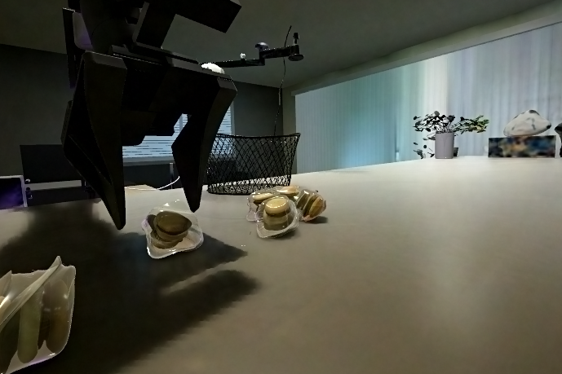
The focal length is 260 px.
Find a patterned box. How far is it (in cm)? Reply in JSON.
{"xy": [520, 147], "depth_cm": 120.8}
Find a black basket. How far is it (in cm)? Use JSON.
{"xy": [220, 192], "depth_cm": 45.0}
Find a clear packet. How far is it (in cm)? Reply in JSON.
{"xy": [182, 228], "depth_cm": 20.0}
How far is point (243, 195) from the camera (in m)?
0.44
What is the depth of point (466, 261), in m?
0.17
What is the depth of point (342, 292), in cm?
13.6
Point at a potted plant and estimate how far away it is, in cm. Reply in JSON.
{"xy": [471, 129], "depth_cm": 123.3}
